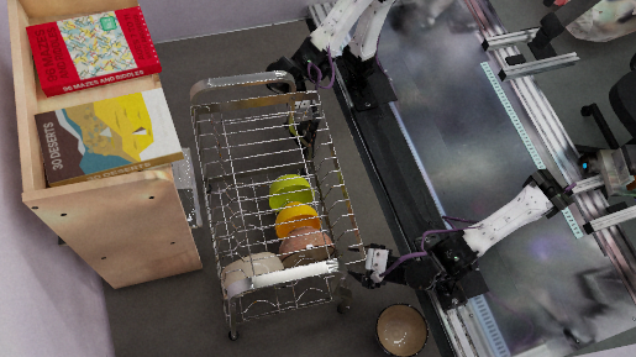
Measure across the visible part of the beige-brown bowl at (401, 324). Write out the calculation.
Actual size ≈ 12.2 cm
Opposite edges: (375, 330), (428, 330)
Apparent size = 428 − 375 = 53 px
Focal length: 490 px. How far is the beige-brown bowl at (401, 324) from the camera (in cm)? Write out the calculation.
Depth = focal length × actual size ÷ apparent size = 490 × 12.2 ÷ 53 = 112.8 cm
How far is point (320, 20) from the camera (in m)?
1.519
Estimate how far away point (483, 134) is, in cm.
144.2
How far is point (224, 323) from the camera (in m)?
1.129
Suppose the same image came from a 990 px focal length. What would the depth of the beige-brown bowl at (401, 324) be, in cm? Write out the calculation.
Depth = focal length × actual size ÷ apparent size = 990 × 12.2 ÷ 53 = 227.9 cm
